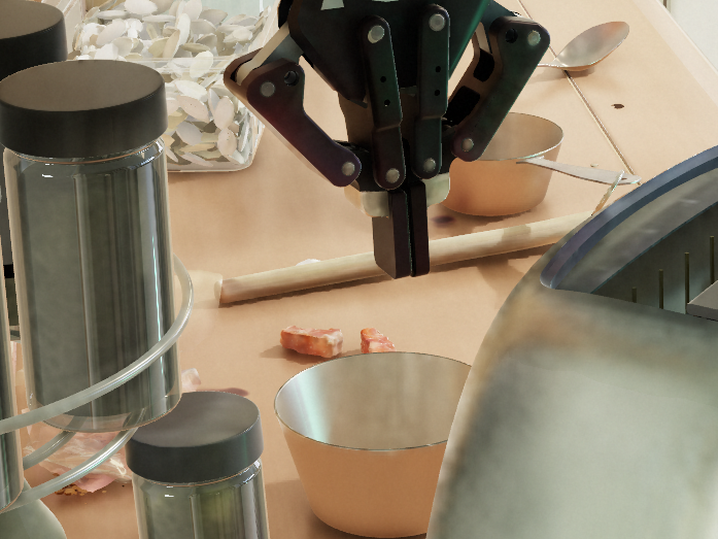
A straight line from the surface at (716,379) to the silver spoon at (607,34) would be 845 mm long.
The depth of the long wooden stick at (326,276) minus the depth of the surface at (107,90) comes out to 479 mm.
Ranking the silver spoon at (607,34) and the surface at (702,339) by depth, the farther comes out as the silver spoon at (607,34).
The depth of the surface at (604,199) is 1078 mm.
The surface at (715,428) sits 567 mm from the camera.
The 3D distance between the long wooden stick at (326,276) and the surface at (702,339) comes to 525 mm.
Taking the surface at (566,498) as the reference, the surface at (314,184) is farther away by 646 mm.
